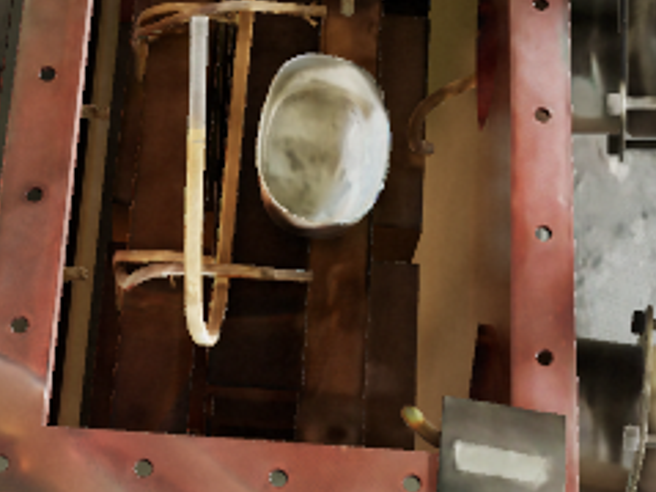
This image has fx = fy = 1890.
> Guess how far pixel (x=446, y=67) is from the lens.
about 1.48 meters
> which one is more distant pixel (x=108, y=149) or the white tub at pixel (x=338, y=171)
pixel (x=108, y=149)
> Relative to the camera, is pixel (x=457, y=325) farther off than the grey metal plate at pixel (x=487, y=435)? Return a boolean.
true
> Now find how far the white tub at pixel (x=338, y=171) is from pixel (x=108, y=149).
about 0.59 meters
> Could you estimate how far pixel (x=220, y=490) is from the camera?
about 1.06 meters
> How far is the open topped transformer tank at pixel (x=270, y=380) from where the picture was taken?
about 1.19 meters
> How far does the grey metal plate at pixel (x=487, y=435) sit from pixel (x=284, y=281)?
about 0.19 meters
